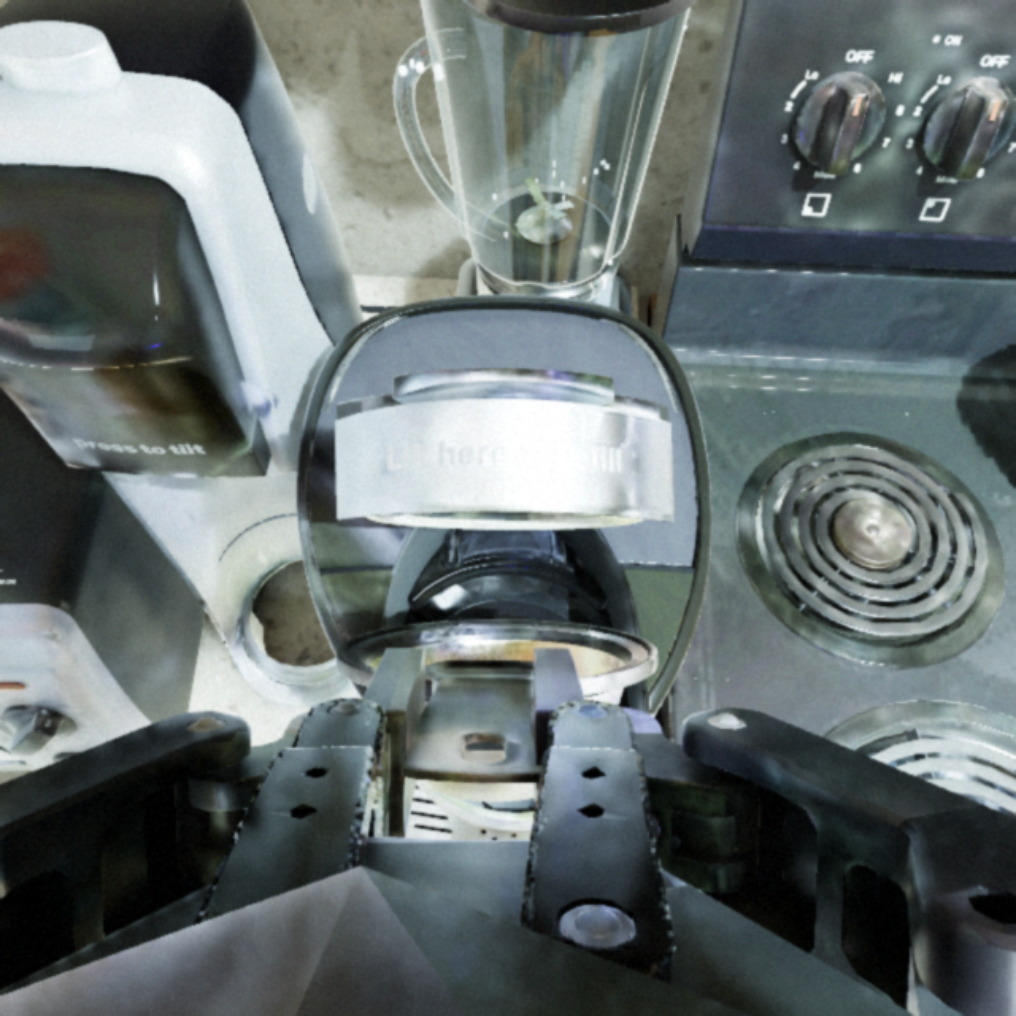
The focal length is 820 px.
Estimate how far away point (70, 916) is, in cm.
9.3
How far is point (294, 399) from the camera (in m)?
0.341
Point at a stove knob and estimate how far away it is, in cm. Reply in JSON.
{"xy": [964, 134], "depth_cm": 45.8}
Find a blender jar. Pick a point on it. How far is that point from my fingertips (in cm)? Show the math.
Where the fingertips would meet: pixel (479, 697), depth ≈ 16.5 cm
Blender jar: pixel (562, 230), depth ≈ 49.7 cm
Ahead = object depth - fingertip depth = 49.7 - 16.5 = 33.2 cm
Right of the fingertips ≈ 3.9 cm
Down from the fingertips ≈ -20.7 cm
Total distance = √(ahead² + right² + down²) = √(33.2² + 3.9² + (-20.7)²) = 39.3 cm
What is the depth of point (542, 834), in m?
0.076
